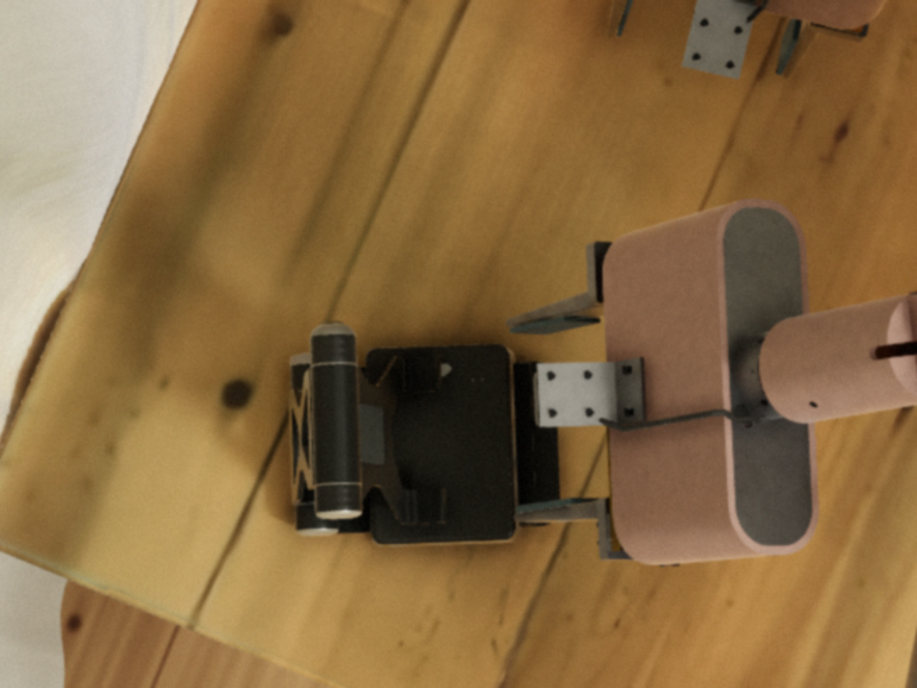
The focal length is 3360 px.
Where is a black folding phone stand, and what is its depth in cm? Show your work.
Position in the image: (403, 414)
Endpoints: (421, 347), (427, 545)
Size in pixels = sqrt((427 - 421)**2 + (545 - 347)**2) = 198 px
Physical size ~ 9.7 cm
Depth = focal length * physical size / size in pixels = 3360 * 9.7 / 198 = 164.6 cm
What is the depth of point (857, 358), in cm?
131.1
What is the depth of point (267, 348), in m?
1.654
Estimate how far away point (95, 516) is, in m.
1.647
